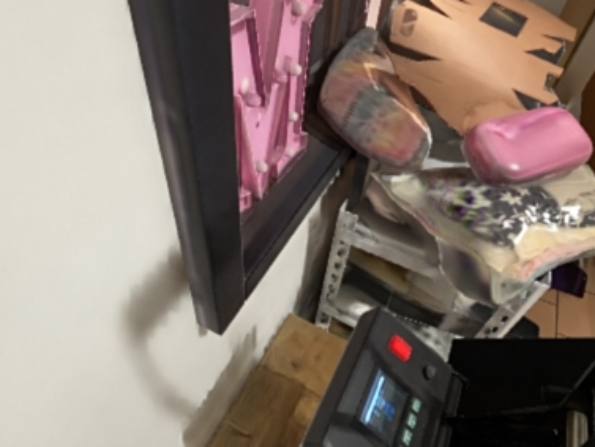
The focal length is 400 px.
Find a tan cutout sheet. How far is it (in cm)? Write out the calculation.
Position in the image: (456, 90)
Opposite edges: (393, 13), (555, 101)
Apparent size = √((555 - 393)² + (101 - 13)²) = 184 px
Actual size ≈ 27.1 cm
Distance from the camera = focal length · actual size / apparent size = 400 · 27.1 / 184 = 58.9 cm
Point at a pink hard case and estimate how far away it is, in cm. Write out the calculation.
Position in the image: (540, 147)
Opposite edges: (466, 161), (585, 133)
Apparent size = √((585 - 466)² + (161 - 133)²) = 122 px
Actual size ≈ 15.4 cm
Distance from the camera = focal length · actual size / apparent size = 400 · 15.4 / 122 = 50.5 cm
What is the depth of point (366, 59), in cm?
61.7
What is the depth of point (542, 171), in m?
0.48
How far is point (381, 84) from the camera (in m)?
0.59
